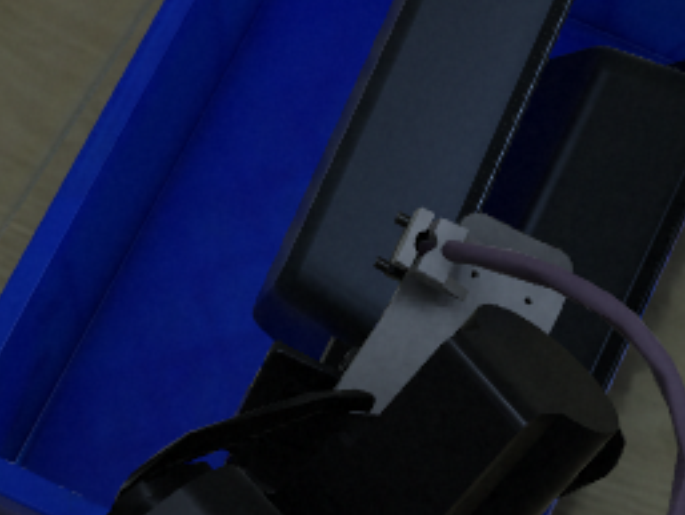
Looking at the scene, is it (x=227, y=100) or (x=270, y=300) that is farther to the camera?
(x=227, y=100)

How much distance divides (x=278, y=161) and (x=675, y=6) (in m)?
0.197

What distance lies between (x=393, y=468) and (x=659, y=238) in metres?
0.413

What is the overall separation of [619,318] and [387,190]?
217mm

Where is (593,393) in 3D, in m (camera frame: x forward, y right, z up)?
(0.965, 0.077, -0.042)

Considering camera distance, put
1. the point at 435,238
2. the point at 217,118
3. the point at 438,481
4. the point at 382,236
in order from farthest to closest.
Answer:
the point at 217,118, the point at 382,236, the point at 435,238, the point at 438,481

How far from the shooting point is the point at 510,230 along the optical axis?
1050mm

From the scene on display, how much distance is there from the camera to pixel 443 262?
101.5 cm

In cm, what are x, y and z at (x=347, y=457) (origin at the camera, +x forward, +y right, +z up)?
(93.7, 0.2, -6.0)

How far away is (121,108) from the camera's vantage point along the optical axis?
1366 millimetres

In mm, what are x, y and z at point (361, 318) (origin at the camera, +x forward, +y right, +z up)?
(1151, 7, -23)

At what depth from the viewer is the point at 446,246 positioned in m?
1.013

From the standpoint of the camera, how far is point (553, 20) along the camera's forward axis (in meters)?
1.177

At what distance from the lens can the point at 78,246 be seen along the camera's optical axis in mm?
1363

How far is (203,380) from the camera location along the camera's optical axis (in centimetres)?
140.4

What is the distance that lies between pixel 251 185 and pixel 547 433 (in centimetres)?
53.0

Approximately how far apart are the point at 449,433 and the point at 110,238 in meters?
0.501

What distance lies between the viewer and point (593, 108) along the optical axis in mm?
1330

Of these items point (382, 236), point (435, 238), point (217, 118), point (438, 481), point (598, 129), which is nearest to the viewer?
point (438, 481)

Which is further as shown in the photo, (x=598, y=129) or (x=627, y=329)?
(x=598, y=129)

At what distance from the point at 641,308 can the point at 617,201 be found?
49 millimetres

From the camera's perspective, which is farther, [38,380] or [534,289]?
[38,380]

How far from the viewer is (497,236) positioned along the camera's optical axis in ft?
3.444
